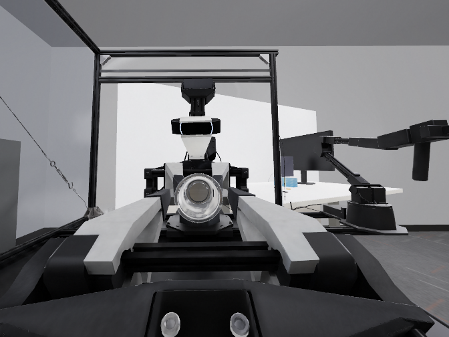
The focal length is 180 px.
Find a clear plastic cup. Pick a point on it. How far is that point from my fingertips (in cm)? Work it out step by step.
Where the fingertips would meet: at (199, 198), depth ≈ 16.3 cm
Clear plastic cup: at (190, 207), depth ≈ 17.9 cm
Ahead = object depth − fingertip depth = 17.9 − 16.3 = 1.6 cm
Right of the fingertips ≈ -0.9 cm
Down from the fingertips ≈ 1.4 cm
Total distance = √(ahead² + right² + down²) = √(1.6² + (-0.9)² + 1.4²) = 2.3 cm
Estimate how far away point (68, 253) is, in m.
0.070
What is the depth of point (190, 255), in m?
0.079
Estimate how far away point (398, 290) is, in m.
0.065
